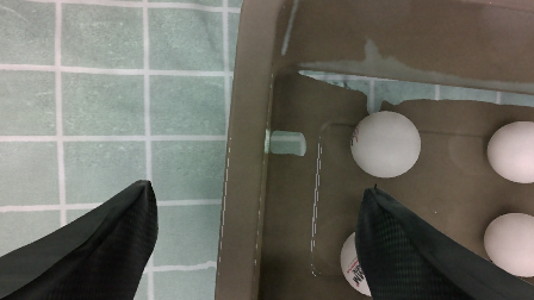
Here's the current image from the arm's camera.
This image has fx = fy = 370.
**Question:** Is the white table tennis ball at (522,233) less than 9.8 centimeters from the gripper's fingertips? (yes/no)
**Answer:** No.

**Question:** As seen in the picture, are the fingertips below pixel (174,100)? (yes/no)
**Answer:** Yes.

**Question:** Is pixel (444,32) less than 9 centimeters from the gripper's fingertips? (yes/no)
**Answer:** No.

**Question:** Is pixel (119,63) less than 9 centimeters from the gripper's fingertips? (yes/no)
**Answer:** No.

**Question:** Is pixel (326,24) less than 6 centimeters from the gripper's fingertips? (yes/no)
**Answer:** No.

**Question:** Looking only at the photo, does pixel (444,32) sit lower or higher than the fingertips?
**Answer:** Higher.

